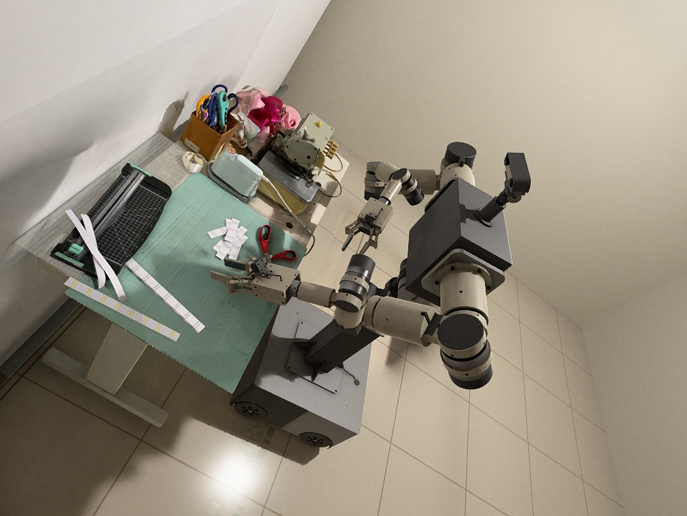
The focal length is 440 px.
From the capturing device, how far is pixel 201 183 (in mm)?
1416

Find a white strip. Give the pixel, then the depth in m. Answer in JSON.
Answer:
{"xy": [114, 306], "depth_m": 1.038}

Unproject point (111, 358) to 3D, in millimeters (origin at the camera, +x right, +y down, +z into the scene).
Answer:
(-769, 333, 1456)

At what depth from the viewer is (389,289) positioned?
153.0 cm

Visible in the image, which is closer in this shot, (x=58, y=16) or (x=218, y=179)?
(x=58, y=16)

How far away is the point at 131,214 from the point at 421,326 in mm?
822

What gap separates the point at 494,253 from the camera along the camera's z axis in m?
1.202

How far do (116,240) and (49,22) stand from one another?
22.78 inches

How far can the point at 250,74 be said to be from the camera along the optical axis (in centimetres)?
217.9

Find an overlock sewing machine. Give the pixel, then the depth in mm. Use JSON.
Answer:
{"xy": [292, 151], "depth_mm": 1500}

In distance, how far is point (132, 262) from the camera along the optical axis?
112.2 cm

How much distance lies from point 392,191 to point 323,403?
0.952 metres

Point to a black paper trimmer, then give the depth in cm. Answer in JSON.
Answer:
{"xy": [135, 217], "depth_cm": 119.4}

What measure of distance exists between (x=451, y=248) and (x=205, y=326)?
0.687 m

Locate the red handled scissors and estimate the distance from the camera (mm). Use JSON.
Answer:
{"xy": [265, 245], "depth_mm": 1406}

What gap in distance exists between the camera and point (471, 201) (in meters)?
1.322

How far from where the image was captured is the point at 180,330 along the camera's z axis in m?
1.101

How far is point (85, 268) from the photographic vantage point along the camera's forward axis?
1036 millimetres

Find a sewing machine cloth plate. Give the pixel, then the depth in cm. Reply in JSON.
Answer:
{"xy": [281, 173], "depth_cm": 152.9}

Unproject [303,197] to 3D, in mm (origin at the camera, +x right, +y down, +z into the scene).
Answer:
(-137, -211, 1525)

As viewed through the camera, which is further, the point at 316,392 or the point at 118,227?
the point at 316,392

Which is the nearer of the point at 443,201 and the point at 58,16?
the point at 58,16

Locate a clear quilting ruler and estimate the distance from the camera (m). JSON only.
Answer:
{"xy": [41, 240], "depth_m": 1.028}
